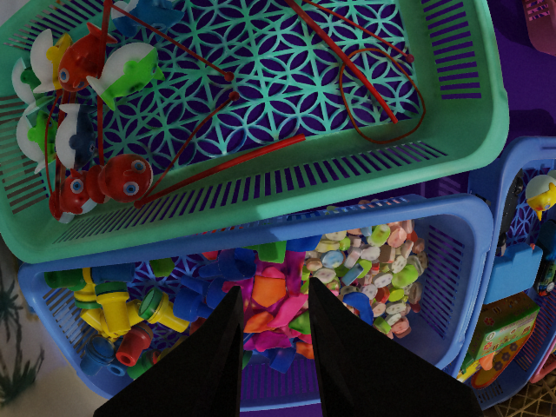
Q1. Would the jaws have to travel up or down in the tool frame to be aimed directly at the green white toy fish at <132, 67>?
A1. Up.

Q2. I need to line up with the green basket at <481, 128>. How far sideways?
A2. 9.6 centimeters to the right.

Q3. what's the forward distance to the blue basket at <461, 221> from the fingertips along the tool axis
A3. 1.5 centimeters.

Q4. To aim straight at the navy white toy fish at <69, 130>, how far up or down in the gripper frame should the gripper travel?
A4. 6.3 centimeters up.

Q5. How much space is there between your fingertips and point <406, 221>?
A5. 8.7 centimeters.

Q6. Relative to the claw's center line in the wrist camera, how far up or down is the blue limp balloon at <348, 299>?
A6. 3.9 centimeters down.

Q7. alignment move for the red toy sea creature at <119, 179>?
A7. 7.4 centimeters to the left and 3.7 centimeters up.

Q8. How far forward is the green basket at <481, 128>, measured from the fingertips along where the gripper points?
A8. 2.3 centimeters.

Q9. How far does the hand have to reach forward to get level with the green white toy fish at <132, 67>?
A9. 4.4 centimeters.

